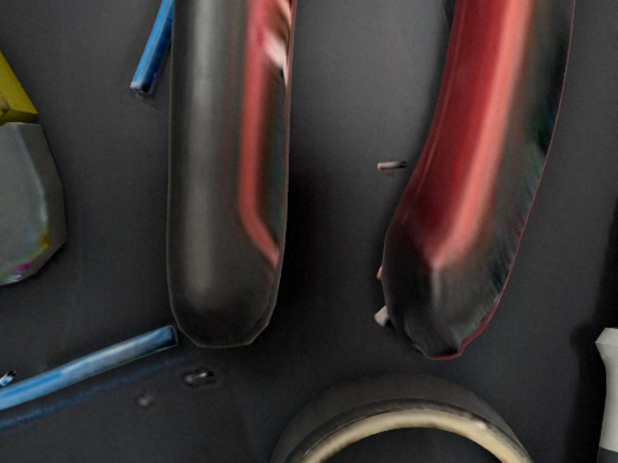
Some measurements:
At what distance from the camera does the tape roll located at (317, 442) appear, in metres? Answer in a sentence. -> From the lens, the tape roll located at (317, 442) is about 0.136 metres away.
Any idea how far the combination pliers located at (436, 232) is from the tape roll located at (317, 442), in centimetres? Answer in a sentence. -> In the real scene, the combination pliers located at (436, 232) and the tape roll located at (317, 442) are separated by 3.7 centimetres, point to point.
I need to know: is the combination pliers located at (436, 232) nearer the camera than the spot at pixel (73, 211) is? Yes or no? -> Yes
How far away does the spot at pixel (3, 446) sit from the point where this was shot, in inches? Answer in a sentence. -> From the lens, the spot at pixel (3, 446) is about 6.0 inches away.
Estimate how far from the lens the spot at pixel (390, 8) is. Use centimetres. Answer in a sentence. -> The distance between the lens and the spot at pixel (390, 8) is 14.6 centimetres.
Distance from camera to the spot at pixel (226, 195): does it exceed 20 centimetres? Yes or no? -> No
